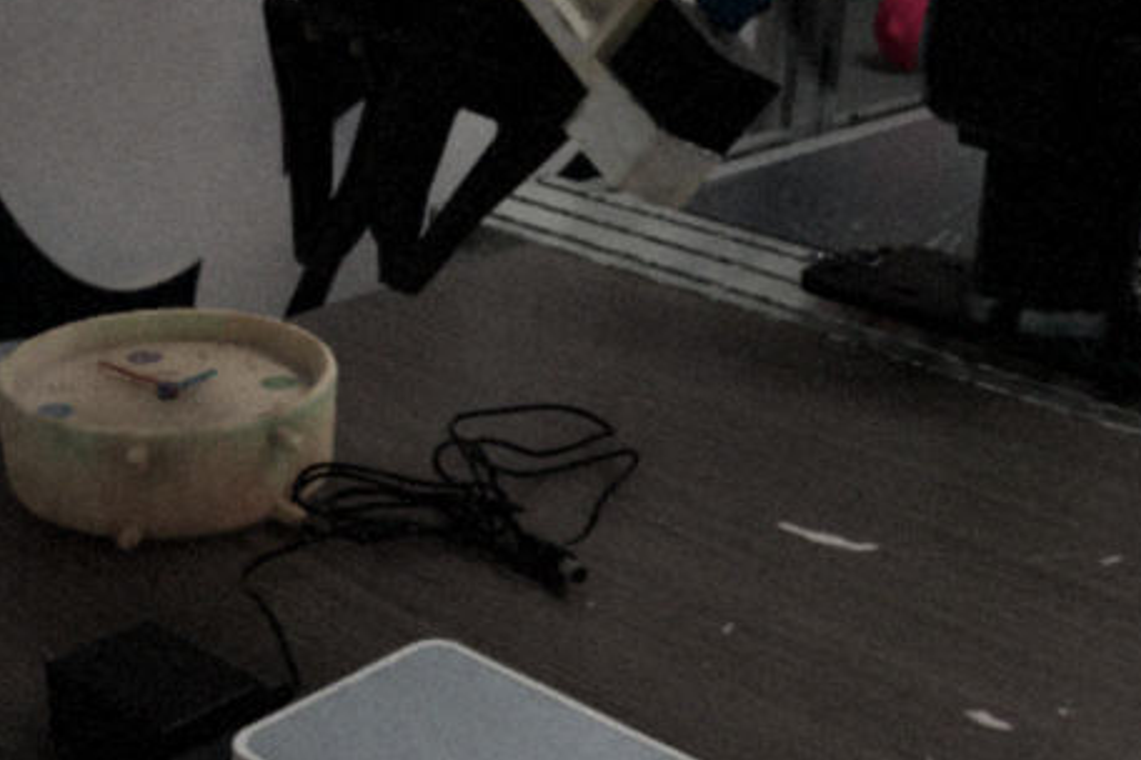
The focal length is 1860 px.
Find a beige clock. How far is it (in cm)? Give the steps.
Pixel: (146, 401)
Endpoints: (2, 448), (334, 402)
Size in pixels = sqrt((334 - 2)^2 + (448 - 402)^2) = 335 px
Real size ≈ 11.0 cm
Depth = focal length * real size / size in pixels = 1860 * 11.0 / 335 = 61.1 cm
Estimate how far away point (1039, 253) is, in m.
0.72
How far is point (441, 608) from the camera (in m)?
0.57
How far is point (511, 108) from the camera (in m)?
0.56
